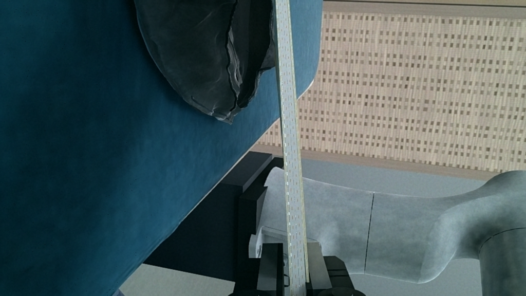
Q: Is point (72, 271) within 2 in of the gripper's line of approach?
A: no
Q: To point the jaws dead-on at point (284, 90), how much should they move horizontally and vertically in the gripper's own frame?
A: left by 0.1 in / up by 2.3 in
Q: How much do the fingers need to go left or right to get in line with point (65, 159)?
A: left by 4.7 in
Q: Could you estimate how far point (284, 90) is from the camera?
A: 6.1 in
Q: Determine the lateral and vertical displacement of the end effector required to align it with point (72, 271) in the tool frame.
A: left by 4.8 in / down by 1.9 in
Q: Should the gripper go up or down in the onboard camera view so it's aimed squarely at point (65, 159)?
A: up
